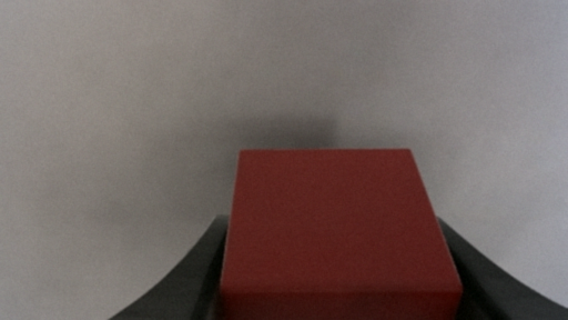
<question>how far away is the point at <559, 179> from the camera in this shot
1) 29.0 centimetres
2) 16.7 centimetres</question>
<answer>2)</answer>
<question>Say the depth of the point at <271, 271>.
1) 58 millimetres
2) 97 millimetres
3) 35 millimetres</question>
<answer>2)</answer>
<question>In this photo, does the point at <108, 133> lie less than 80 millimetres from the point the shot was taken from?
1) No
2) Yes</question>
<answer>1)</answer>
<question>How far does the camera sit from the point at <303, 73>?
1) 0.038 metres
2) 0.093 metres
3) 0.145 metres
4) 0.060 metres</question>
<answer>3)</answer>
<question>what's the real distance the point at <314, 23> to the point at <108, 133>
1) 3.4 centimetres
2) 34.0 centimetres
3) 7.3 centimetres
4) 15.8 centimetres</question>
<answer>3)</answer>
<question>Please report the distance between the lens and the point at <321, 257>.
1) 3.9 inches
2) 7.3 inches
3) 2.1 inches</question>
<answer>1)</answer>
